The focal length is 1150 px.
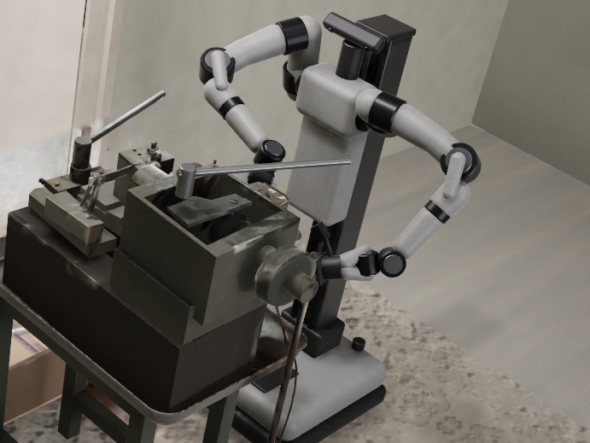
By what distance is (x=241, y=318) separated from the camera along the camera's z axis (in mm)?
2489

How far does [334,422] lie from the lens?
3.340 metres

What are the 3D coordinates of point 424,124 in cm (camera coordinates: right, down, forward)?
(30.7, -23.0, 272.0)

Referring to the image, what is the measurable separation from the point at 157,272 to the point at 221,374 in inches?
12.02

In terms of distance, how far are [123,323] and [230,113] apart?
2.038ft

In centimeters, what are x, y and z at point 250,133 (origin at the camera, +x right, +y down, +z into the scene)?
(-10.7, -21.1, 276.9)

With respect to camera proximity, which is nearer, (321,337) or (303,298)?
(303,298)

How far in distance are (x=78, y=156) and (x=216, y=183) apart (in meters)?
0.361

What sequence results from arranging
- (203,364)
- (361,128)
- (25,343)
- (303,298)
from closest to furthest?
(303,298) → (203,364) → (361,128) → (25,343)

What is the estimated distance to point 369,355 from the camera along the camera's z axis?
3.492 meters

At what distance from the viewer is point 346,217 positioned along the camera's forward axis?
3.205 meters

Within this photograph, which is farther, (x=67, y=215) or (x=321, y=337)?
(x=321, y=337)

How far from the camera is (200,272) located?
227.9cm

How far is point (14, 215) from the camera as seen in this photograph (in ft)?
8.694

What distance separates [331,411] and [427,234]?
821 millimetres

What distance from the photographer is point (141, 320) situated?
2.407m

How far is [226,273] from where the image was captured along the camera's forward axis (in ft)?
7.525

